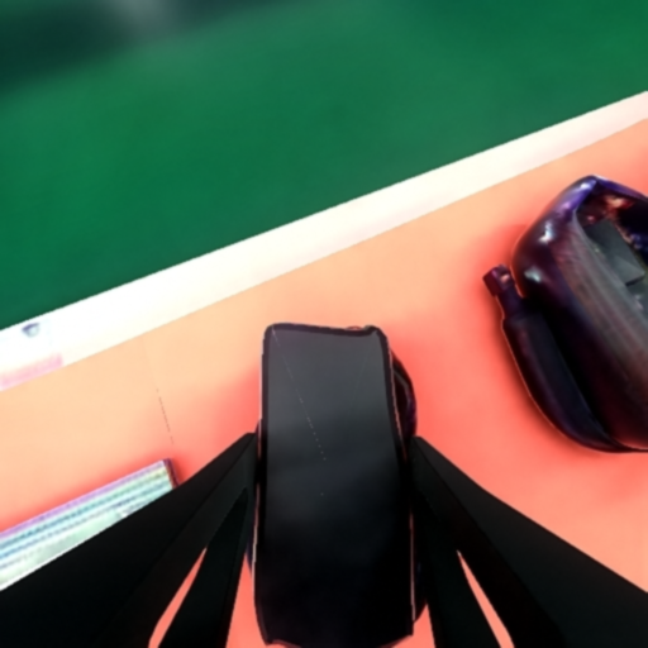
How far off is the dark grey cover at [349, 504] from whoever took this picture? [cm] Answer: approx. 10.1 centimeters
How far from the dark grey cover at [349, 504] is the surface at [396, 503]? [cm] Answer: approx. 1.3 centimeters
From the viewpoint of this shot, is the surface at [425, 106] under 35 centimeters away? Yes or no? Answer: yes
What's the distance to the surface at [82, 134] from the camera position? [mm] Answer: approx. 232 millimeters
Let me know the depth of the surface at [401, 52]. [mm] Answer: approx. 237 millimeters
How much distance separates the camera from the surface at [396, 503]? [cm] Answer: approx. 10.1 centimeters
